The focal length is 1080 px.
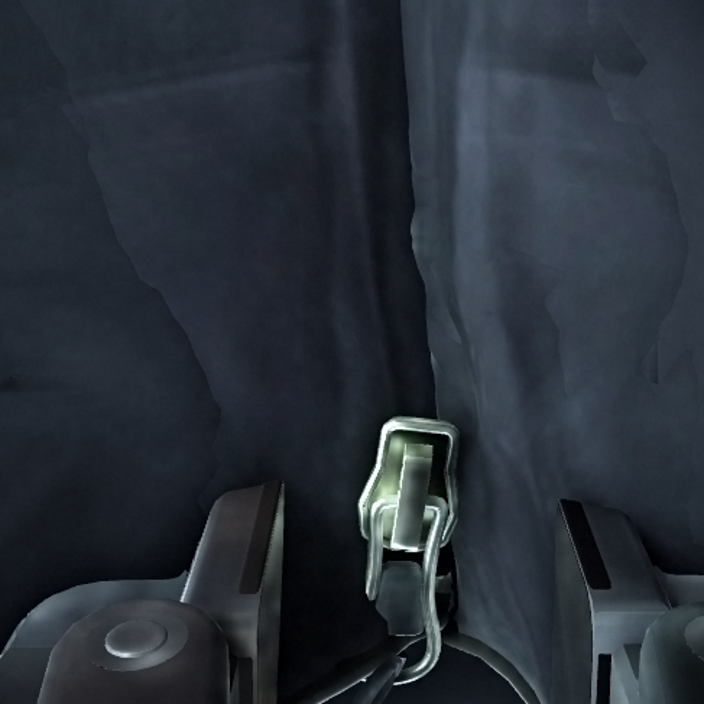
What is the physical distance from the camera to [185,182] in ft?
0.309

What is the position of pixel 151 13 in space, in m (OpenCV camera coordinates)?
(-0.018, -0.030, 0.094)

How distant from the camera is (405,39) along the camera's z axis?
0.100 metres

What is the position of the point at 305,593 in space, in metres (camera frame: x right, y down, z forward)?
(-0.004, 0.023, 0.103)

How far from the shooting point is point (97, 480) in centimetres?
9.5

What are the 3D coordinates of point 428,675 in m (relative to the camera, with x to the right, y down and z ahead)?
(0.010, 0.042, 0.141)

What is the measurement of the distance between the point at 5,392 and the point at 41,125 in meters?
0.023

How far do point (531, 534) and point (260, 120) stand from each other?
4.5cm

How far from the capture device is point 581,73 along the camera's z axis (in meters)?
0.091

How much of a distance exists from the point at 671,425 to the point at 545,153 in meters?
0.026

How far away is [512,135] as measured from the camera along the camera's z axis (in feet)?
0.306

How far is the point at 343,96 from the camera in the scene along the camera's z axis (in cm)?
9.9

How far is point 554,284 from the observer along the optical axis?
0.096 m

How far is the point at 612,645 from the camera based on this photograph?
0.264 ft

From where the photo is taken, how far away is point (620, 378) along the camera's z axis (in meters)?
0.094

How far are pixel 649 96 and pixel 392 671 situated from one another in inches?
2.36

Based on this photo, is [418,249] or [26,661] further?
[418,249]

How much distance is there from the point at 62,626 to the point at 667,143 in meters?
0.063
